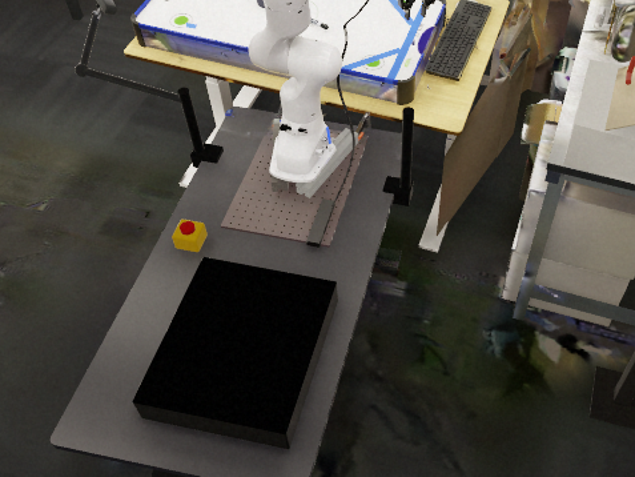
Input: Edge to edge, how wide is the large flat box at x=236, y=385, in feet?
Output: Approximately 1.2 feet.
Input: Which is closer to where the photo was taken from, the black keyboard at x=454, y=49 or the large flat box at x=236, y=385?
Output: I'd say the large flat box.
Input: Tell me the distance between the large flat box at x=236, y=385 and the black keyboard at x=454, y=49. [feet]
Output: roughly 4.8 feet
